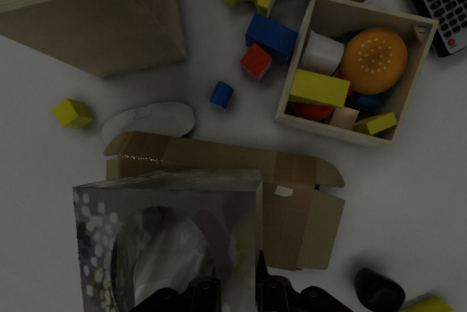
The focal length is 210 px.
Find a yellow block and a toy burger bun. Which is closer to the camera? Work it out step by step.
Yellow block: pixel (425, 310), depth ≈ 29.8 cm
Toy burger bun: pixel (374, 49), depth ≈ 22.7 cm
Compare the depths: 22.7 < 29.8
Closer to the camera: toy burger bun
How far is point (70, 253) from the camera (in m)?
0.35
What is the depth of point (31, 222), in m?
0.35
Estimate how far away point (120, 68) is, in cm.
28.9
